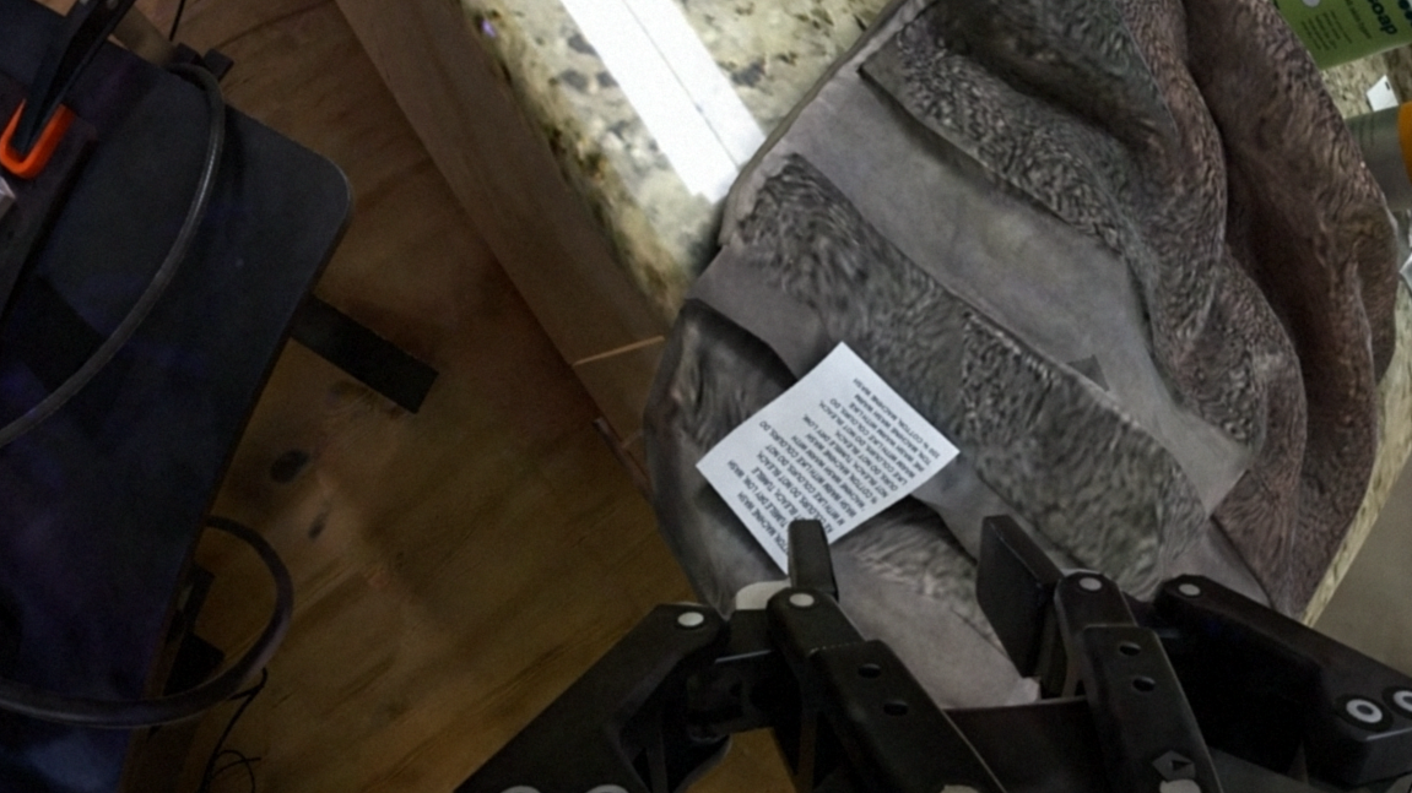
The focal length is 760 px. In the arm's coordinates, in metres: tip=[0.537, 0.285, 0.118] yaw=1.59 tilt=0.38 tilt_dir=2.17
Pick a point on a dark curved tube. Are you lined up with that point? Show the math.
Dark curved tube: at (111, 345)
Spot straight below the gripper: (807, 516)
Offset right in the image ≈ -0.253 m
Offset up in the image ≈ 0.060 m
Image right, in the arm's axes = (cos(yaw), sin(yaw)) = (cos(1.59), sin(1.59)) = (-0.019, 1.000)
Image up, in the arm's axes = (-sin(yaw), cos(yaw)) = (-1.000, -0.019)
Move = offset right × image right + offset up × image up = -0.253 × (-0.019, 1.000) + 0.060 × (-1.000, -0.019) = (-0.055, -0.254) m
New position = tip + move = (0.537, 0.285) + (-0.055, -0.254) = (0.482, 0.031) m
Distance to move = √((-0.055)² + (-0.254)²) = 0.260 m
Lined up (within 0.02 m)? 0.260 ≥ 0.02, so no
